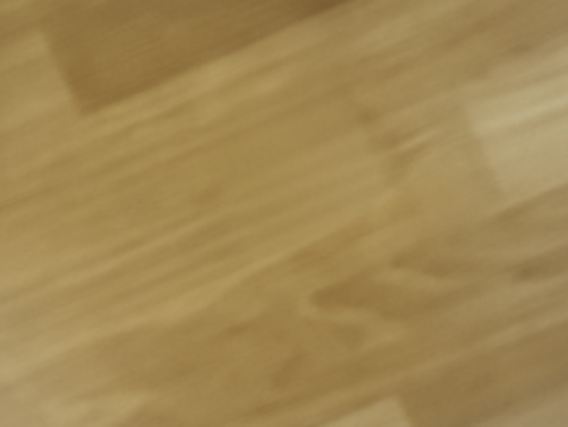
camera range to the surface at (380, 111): 0.31m
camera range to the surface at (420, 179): 0.31m
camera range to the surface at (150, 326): 0.31m
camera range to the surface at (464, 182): 0.31m
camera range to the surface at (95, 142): 0.31m
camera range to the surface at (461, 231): 0.31m
